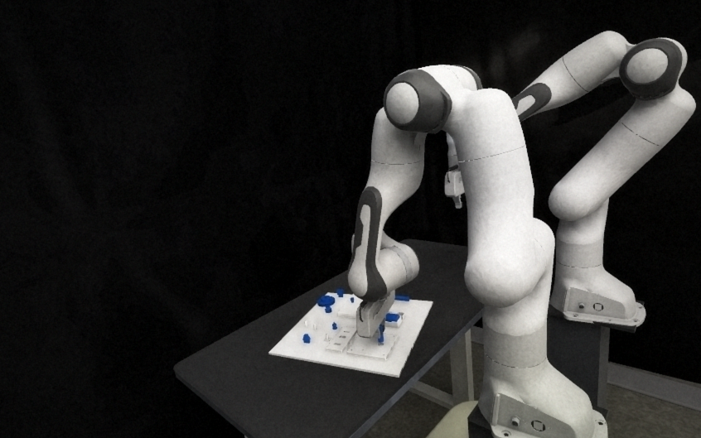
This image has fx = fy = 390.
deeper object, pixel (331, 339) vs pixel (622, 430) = pixel (622, 430)
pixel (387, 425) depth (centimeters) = 185.6
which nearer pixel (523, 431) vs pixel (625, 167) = pixel (523, 431)
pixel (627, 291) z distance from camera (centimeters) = 108.6
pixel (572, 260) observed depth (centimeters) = 109.8
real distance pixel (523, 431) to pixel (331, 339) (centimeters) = 54.2
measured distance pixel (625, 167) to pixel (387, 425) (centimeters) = 148.6
